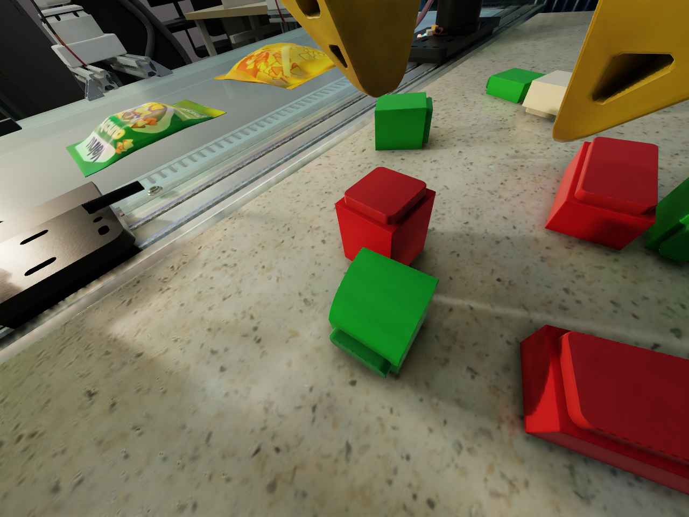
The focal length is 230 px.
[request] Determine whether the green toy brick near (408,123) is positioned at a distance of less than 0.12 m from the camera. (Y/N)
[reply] N
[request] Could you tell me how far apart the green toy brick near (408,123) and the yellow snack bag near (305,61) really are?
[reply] Looks like 0.284 m.
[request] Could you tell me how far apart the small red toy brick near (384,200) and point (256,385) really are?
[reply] Approximately 0.094 m.
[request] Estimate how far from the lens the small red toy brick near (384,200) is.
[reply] 0.093 m or so.
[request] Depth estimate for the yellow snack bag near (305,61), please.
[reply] Roughly 0.353 m.
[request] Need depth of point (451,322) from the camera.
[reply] The depth is 0.103 m.
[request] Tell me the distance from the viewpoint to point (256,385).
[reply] I'd say 0.097 m.
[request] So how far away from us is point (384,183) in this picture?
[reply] 0.100 m.
